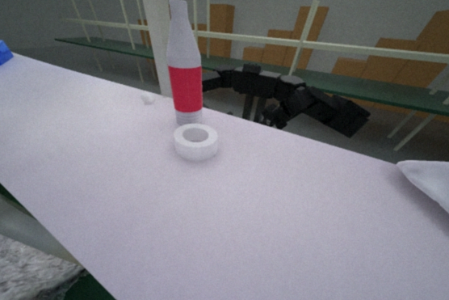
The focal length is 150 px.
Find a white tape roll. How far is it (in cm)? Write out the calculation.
Pixel: (180, 137)
Edge pixels: (174, 142), (217, 142)
Span in pixels = 217 - 174 = 43 px
True span ≈ 7.6 cm
Distance from the camera = focal length * true span / span in pixels = 150 * 7.6 / 43 = 26.5 cm
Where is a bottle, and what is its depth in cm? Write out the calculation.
Pixel: (178, 58)
Edge pixels: (168, 73), (201, 69)
Span in pixels = sqrt((201 - 168)^2 + (73 - 69)^2) = 33 px
True span ≈ 6.4 cm
Distance from the camera = focal length * true span / span in pixels = 150 * 6.4 / 33 = 29.1 cm
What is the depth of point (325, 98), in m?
0.530
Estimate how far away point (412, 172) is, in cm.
23.8
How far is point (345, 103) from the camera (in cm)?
54.1
